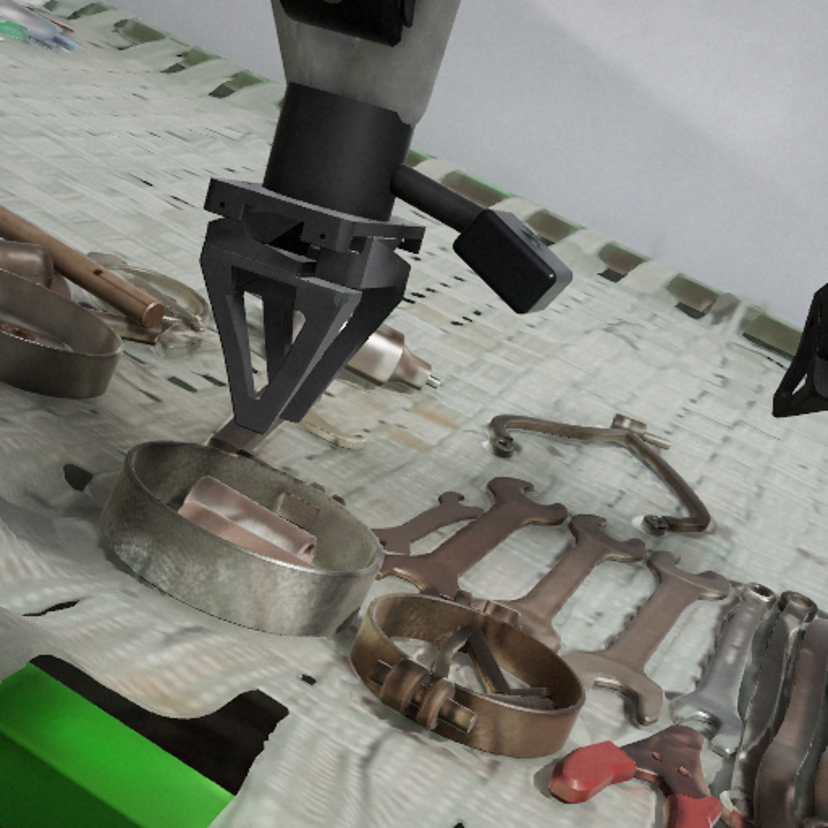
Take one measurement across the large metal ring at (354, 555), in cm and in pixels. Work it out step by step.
True size ≈ 12.4 cm
Edges: (115, 482), (366, 594)
Size in the image = sqrt((366 - 115)^2 + (594 - 482)^2) = 275 px
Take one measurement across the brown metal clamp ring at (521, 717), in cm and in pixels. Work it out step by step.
True size ≈ 10.1 cm
Edges: (360, 625), (579, 714)
Size in the image = sqrt((579 - 360)^2 + (714 - 625)^2) = 236 px
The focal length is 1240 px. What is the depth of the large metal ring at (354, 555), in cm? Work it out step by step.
Depth = focal length * true size / size in the image = 1240 * 12.4 / 275 = 55.9 cm
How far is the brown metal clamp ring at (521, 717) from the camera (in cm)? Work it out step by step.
Depth = focal length * true size / size in the image = 1240 * 10.1 / 236 = 53.1 cm
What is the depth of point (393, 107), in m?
0.51
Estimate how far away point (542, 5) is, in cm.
159.9
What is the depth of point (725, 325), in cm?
145.3
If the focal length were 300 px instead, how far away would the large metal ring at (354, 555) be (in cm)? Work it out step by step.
Depth = focal length * true size / size in the image = 300 * 12.4 / 275 = 13.5 cm
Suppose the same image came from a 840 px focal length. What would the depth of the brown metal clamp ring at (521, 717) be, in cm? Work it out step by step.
Depth = focal length * true size / size in the image = 840 * 10.1 / 236 = 35.9 cm
